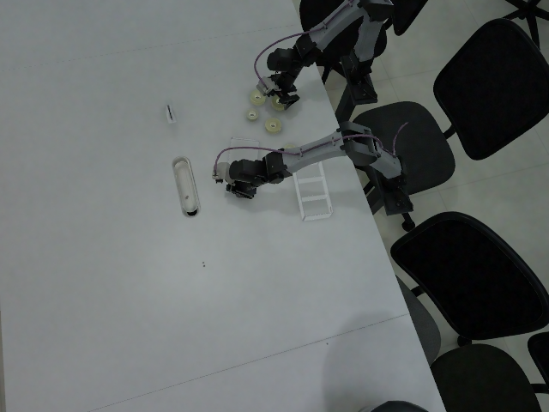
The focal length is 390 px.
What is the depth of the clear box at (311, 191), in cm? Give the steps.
Actual size ≈ 11.0 cm
Edge pixels: (297, 195), (328, 188)
Size in pixels = √((328 − 297)² + (195 − 188)²) = 32 px
Distance = focal length × actual size ÷ size in pixels = 390 × 11.0 ÷ 32 = 134.1 cm
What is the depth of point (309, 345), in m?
1.221
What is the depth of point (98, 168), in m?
1.354
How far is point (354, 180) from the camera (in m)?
1.425
